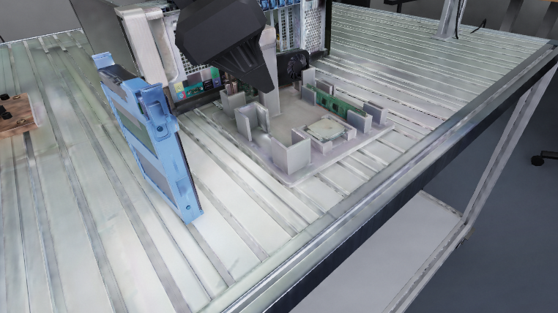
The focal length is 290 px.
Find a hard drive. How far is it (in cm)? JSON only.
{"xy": [154, 112], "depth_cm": 22.9}
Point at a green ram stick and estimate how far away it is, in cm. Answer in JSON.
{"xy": [340, 110], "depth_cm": 45.7}
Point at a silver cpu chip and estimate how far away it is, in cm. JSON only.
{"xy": [323, 126], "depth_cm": 41.9}
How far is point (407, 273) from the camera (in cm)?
96.3
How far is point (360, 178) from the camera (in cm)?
38.0
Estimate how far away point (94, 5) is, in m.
0.49
